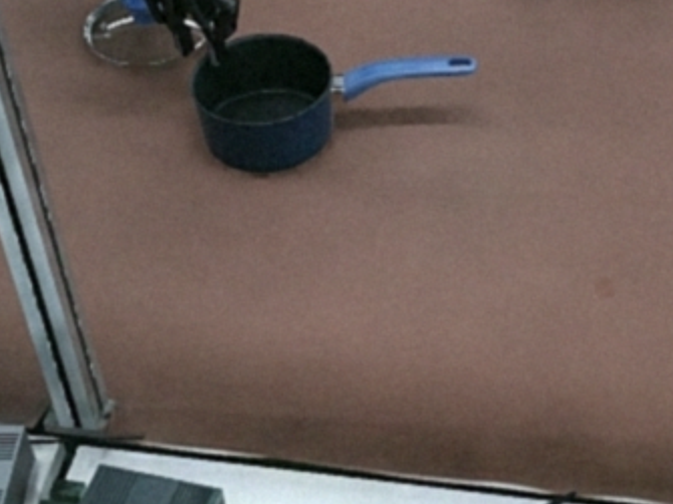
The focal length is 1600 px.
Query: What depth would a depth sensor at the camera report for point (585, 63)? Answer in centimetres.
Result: Judging by eye, point (585, 63) is 202 centimetres from the camera.
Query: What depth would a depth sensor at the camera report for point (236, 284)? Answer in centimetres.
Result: Judging by eye, point (236, 284) is 180 centimetres from the camera.
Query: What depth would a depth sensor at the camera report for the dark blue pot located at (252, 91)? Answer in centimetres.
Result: Judging by eye, the dark blue pot located at (252, 91) is 202 centimetres from the camera.
